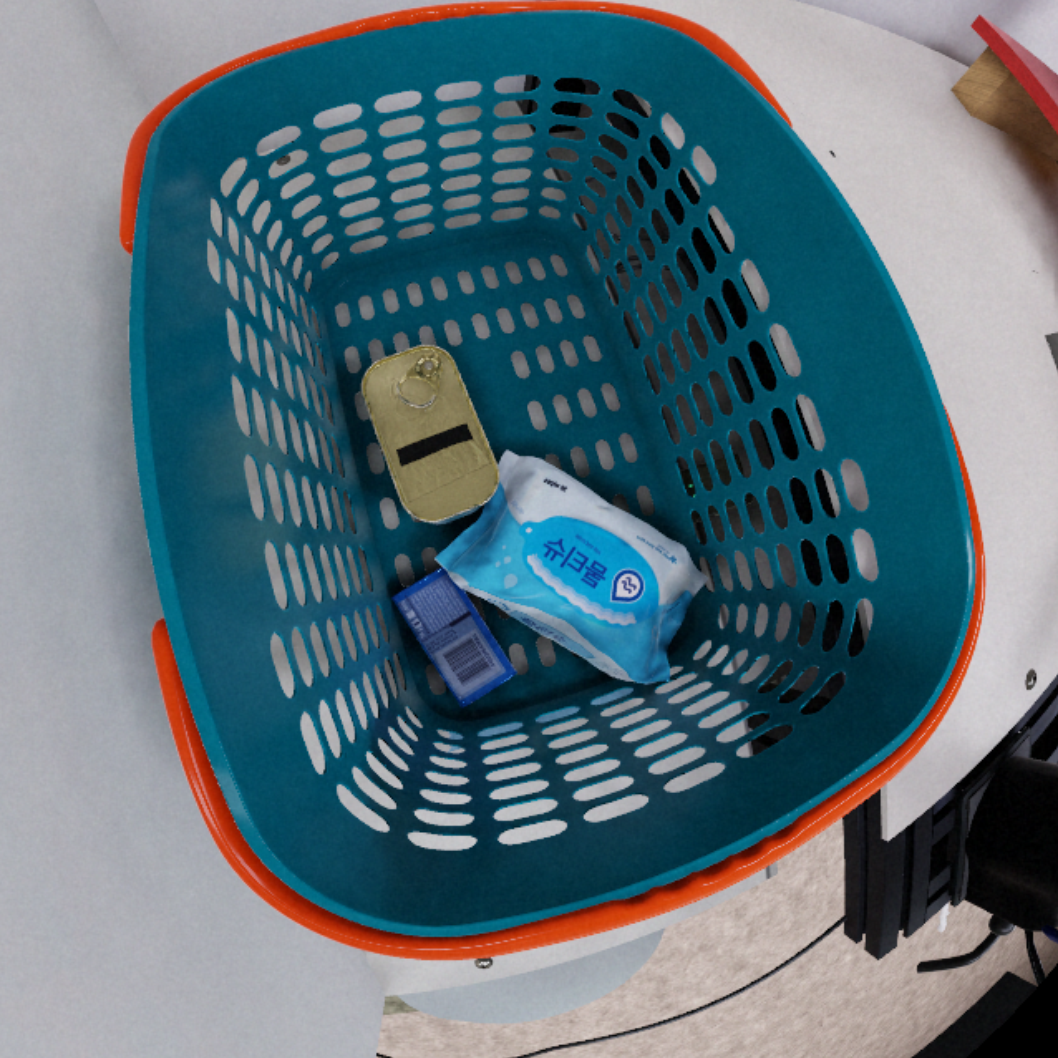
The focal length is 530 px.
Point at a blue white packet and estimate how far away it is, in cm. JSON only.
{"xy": [534, 551], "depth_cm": 27.5}
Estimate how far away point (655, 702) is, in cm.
25.4
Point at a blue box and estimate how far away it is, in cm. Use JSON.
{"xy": [481, 655], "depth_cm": 29.8}
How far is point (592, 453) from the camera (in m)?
0.341
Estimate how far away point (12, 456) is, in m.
0.138
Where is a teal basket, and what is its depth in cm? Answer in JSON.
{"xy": [213, 536], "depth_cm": 14.8}
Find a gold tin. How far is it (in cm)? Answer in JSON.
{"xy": [431, 491], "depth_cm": 28.7}
